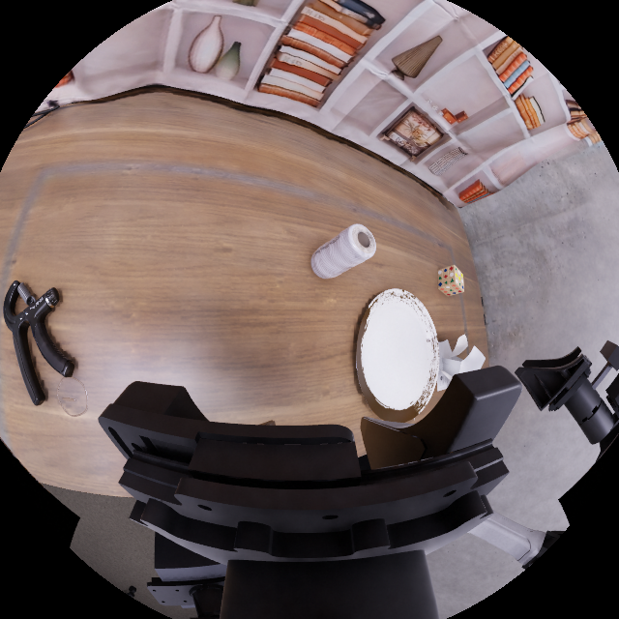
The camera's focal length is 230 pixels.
Planning a pinch grasp on the white thread spool: how wide is it, in mm? Number only.
48
What distance is the white plate from the camera at, in mm? Number only.
440
